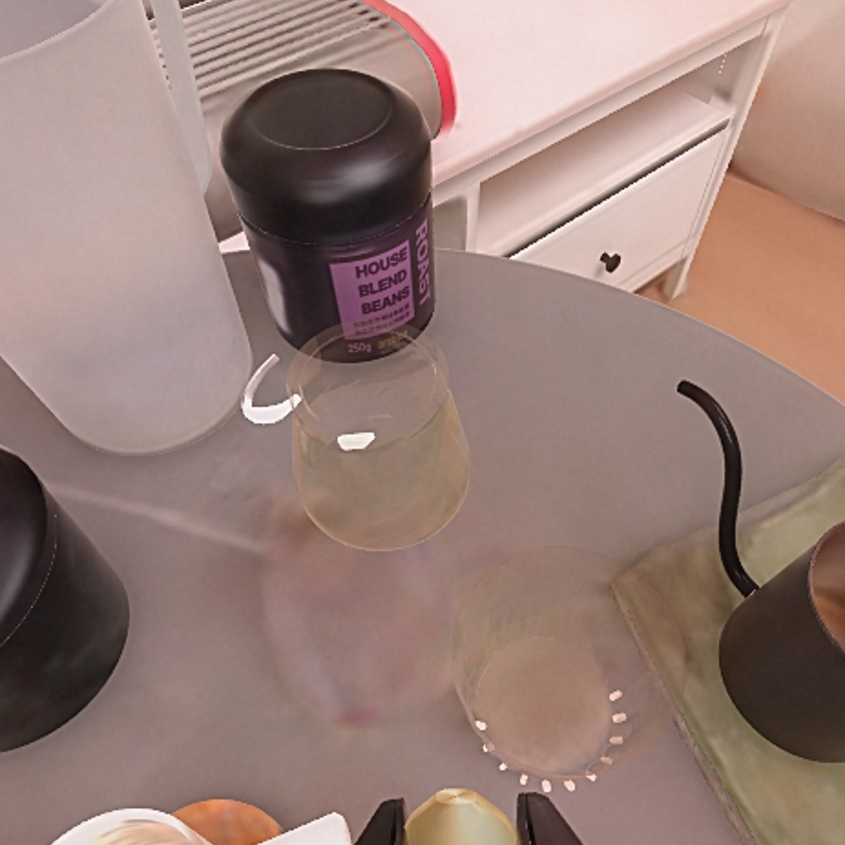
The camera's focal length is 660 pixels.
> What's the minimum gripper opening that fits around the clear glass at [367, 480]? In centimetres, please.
8.7 centimeters
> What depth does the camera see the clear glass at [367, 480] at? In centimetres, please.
29.5 centimeters
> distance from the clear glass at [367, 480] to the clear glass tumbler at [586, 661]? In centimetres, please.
13.4 centimeters
